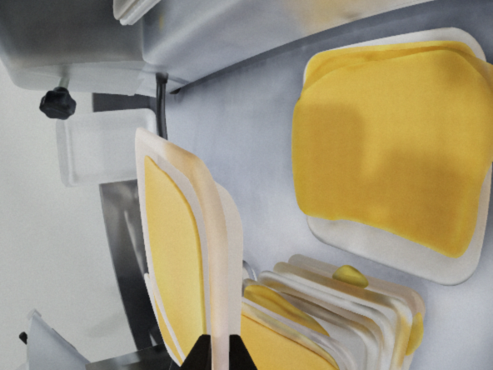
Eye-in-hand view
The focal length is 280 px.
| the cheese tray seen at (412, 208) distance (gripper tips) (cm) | 13 |
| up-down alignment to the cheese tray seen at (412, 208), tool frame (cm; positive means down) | -2 |
